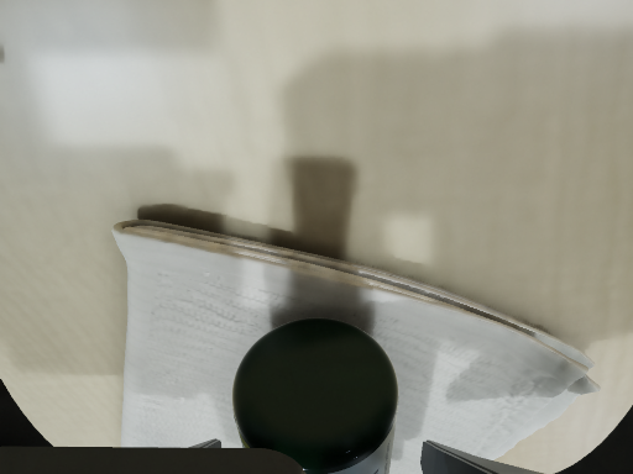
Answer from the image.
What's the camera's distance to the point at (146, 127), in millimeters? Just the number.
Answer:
118
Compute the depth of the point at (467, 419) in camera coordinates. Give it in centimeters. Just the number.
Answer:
17.3
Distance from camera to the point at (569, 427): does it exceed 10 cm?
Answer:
yep
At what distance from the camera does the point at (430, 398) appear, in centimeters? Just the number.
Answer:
16.6
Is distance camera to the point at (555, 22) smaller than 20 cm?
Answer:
yep
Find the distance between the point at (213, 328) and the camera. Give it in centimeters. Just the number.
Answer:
15.0
